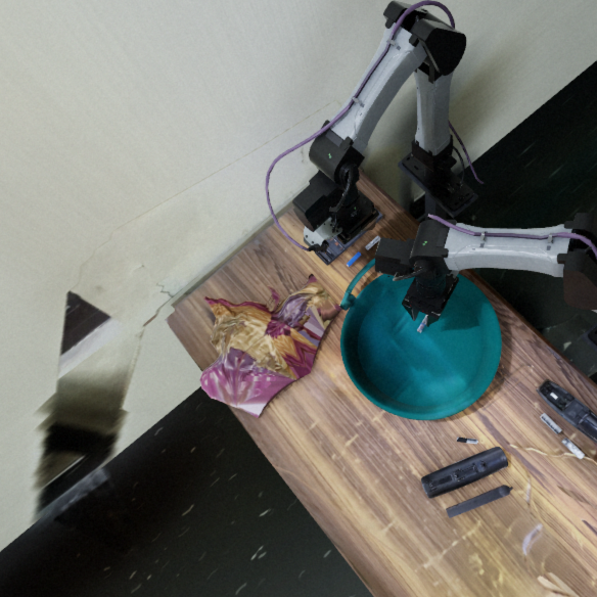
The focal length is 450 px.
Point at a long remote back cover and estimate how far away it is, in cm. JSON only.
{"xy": [468, 505], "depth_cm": 93.0}
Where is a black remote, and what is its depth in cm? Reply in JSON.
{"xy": [457, 473], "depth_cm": 94.2}
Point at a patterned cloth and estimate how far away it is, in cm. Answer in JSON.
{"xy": [263, 338], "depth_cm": 104.3}
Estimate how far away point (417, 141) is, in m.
0.965
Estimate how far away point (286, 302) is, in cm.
107.9
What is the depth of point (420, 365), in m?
1.013
